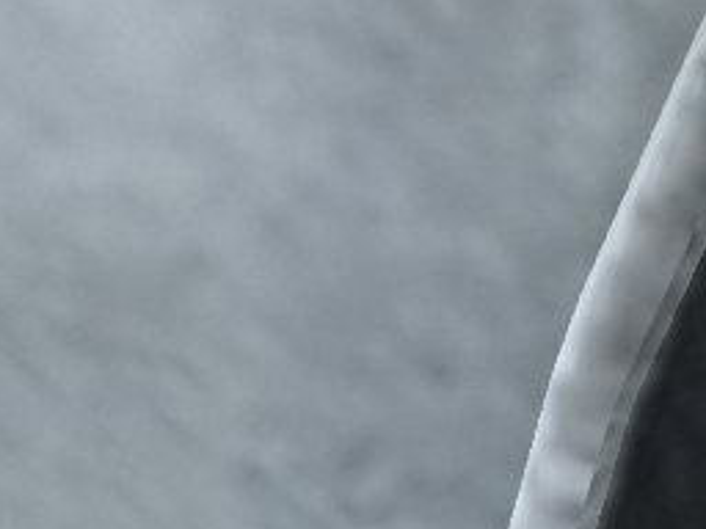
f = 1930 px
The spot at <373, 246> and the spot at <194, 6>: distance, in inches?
0.6
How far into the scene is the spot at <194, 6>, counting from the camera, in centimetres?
9.9
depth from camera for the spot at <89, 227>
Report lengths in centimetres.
10.0
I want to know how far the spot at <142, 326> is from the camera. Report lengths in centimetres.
10.2
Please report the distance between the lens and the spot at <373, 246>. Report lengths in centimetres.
10.2
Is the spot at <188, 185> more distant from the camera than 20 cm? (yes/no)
No
